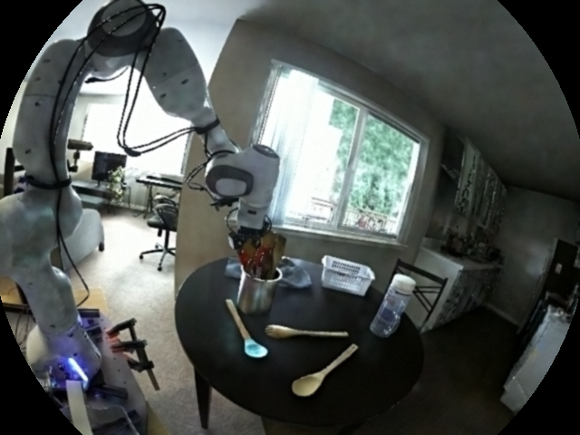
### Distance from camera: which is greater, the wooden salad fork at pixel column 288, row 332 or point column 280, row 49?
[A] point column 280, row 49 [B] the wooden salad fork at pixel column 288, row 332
A

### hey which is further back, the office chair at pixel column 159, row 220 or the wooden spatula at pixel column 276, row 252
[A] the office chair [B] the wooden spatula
A

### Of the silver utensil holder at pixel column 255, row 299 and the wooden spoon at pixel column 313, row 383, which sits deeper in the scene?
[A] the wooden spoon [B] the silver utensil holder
B

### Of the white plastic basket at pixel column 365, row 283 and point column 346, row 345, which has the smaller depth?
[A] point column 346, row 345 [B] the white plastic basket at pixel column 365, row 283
A

